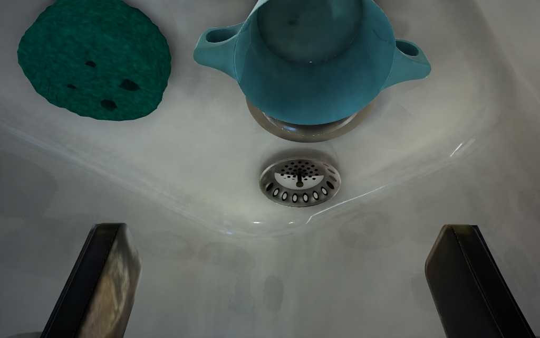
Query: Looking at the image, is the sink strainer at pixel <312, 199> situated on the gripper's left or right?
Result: right
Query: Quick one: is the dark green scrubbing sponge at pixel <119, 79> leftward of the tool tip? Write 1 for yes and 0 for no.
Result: 1
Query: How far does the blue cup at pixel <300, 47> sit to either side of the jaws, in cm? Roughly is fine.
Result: 2 cm right
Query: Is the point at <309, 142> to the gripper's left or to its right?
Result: right
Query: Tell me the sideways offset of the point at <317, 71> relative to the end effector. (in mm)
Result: 33 mm right
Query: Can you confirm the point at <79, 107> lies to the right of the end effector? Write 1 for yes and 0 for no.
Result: 0
